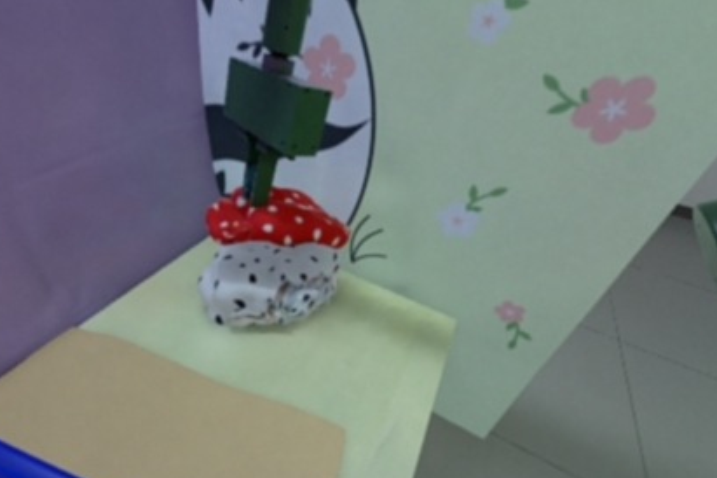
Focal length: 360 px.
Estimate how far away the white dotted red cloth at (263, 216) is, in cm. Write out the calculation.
Physical span ≈ 18.1 cm
Edge pixels: (206, 214), (336, 219)
Span in pixels = √((336 - 206)² + (219 - 214)²) = 130 px
Depth = focal length · physical span / span in pixels = 360 · 18.1 / 130 = 50.1 cm
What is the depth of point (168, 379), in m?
0.47
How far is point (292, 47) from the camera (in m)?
0.38
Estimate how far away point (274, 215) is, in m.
0.46
